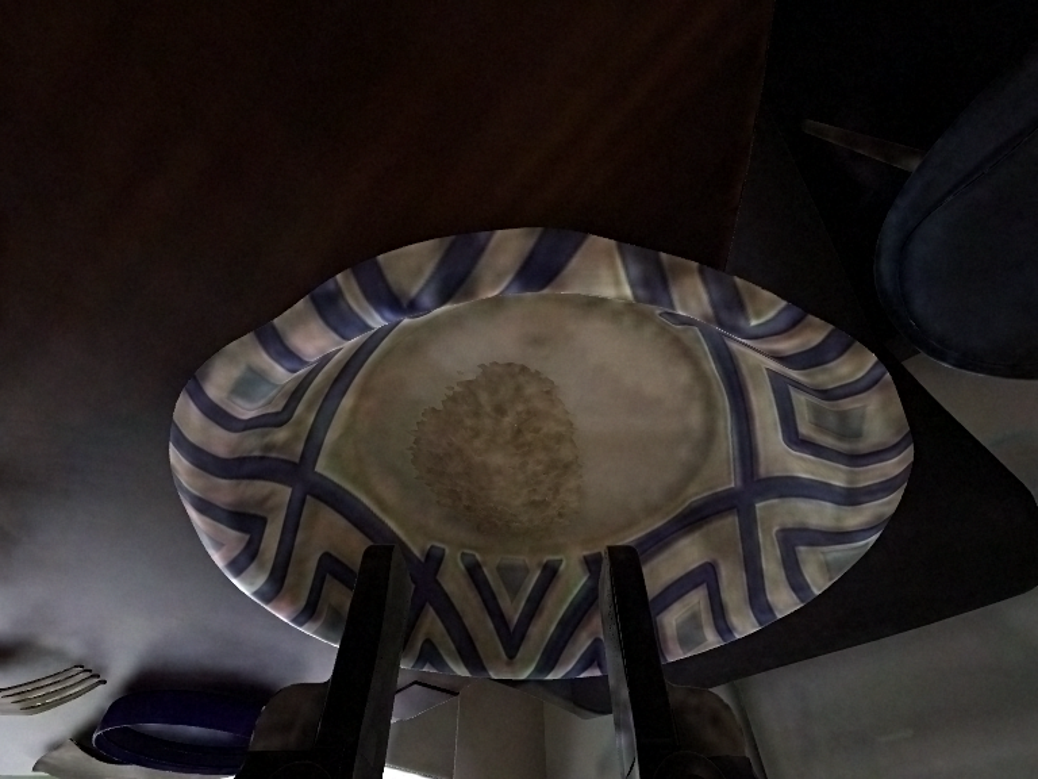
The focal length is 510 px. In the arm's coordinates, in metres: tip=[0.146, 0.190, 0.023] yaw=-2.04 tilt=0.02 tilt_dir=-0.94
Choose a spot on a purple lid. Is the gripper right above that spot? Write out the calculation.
Purple lid: pixel (166, 743)
Where the gripper would land: (505, 467)
Error right in the picture ≈ -0.208 m
Error up in the picture ≈ -0.255 m
Picture right, in the arm's axes = (cos(yaw), sin(yaw)) = (cos(-2.04), sin(-2.04)) = (-0.452, -0.892)
Picture up, in the arm's axes = (-sin(yaw), cos(yaw)) = (0.892, -0.452)
Move = error right * picture right + error up * picture up = -0.208 * (-0.452, -0.892) + (-0.255) * (0.892, -0.452) = (-0.133, 0.301) m
New position = tip + move = (0.146, 0.190) + (-0.133, 0.301) = (0.013, 0.491) m
Distance to move = sqrt((-0.133)^2 + 0.301^2) = 0.329 m
Lined up (within 0.02 m)? 0.329 >= 0.02, so no
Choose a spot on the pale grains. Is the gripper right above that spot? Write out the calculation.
Pale grains: pixel (511, 413)
Where the gripper would land: (505, 467)
Error right in the picture ≈ 0.001 m
Error up in the picture ≈ 0.017 m
Picture right, in the arm's axes = (cos(yaw), sin(yaw)) = (cos(-2.04), sin(-2.04)) = (-0.452, -0.892)
Picture up, in the arm's axes = (-sin(yaw), cos(yaw)) = (0.892, -0.452)
Move = error right * picture right + error up * picture up = 0.001 * (-0.452, -0.892) + 0.017 * (0.892, -0.452) = (0.015, -0.009) m
New position = tip + move = (0.146, 0.190) + (0.015, -0.009) = (0.161, 0.181) m
Distance to move = sqrt(0.015^2 + (-0.009)^2) = 0.017 m
Lined up (within 0.02 m)? 0.017 < 0.02, so yes
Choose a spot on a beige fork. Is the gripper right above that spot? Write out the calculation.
Beige fork: pixel (15, 701)
Where the gripper would land: (505, 467)
Error right in the picture ≈ -0.229 m
Error up in the picture ≈ -0.156 m
Picture right, in the arm's axes = (cos(yaw), sin(yaw)) = (cos(-2.04), sin(-2.04)) = (-0.452, -0.892)
Picture up, in the arm's axes = (-sin(yaw), cos(yaw)) = (0.892, -0.452)
Move = error right * picture right + error up * picture up = -0.229 * (-0.452, -0.892) + (-0.156) * (0.892, -0.452) = (-0.036, 0.275) m
New position = tip + move = (0.146, 0.190) + (-0.036, 0.275) = (0.110, 0.465) m
Distance to move = sqrt((-0.036)^2 + 0.275^2) = 0.277 m
Lined up (within 0.02 m)? 0.277 >= 0.02, so no
